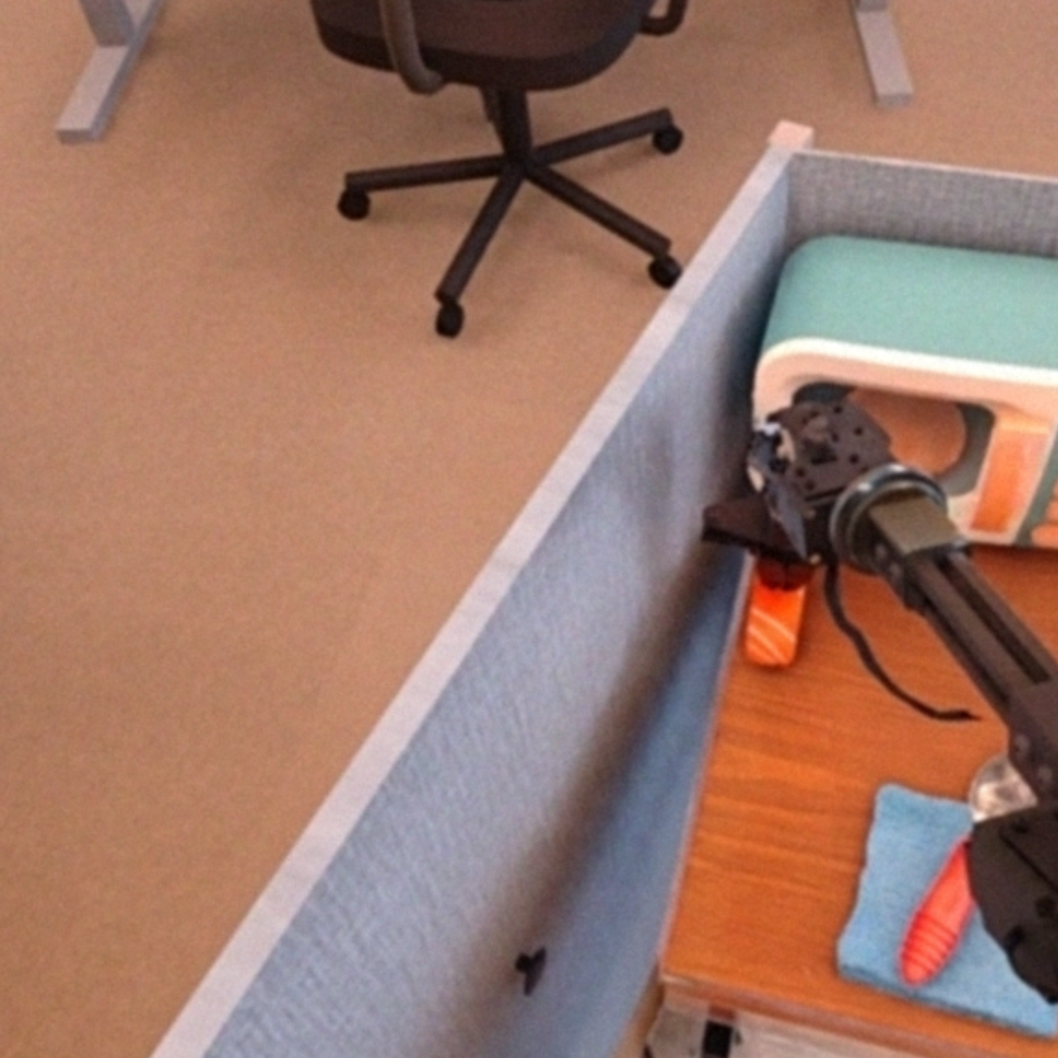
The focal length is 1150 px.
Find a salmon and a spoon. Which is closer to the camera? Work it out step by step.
Salmon: at (775, 621), depth ≈ 66.7 cm
Spoon: at (934, 914), depth ≈ 56.2 cm
Compare the depths: 56.2 < 66.7
Closer to the camera: spoon
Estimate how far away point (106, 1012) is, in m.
1.24
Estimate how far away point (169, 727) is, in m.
1.45
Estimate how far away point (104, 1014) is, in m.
1.24
